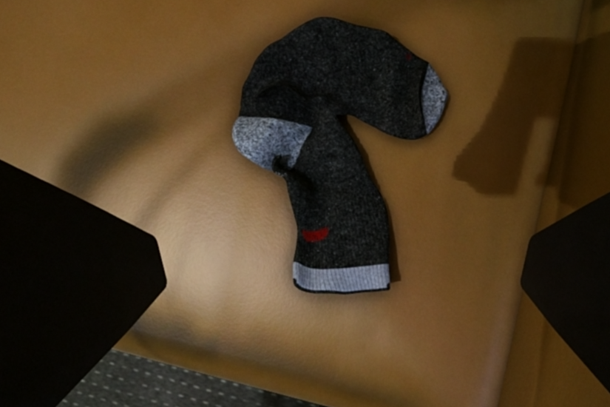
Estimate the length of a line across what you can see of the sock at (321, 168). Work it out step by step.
Physical size ≈ 18.0 cm
Edge pixels: (292, 265), (364, 26)
Apparent size = √((364 - 292)² + (265 - 26)²) = 250 px
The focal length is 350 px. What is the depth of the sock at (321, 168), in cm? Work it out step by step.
Depth = focal length × physical size / apparent size = 350 × 18.0 / 250 = 25.2 cm
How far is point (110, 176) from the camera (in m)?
0.27
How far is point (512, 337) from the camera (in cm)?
27.3
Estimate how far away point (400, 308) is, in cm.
25.8
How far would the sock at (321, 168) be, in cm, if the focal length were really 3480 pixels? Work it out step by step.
Depth = focal length × physical size / apparent size = 3480 × 18.0 / 250 = 250.6 cm
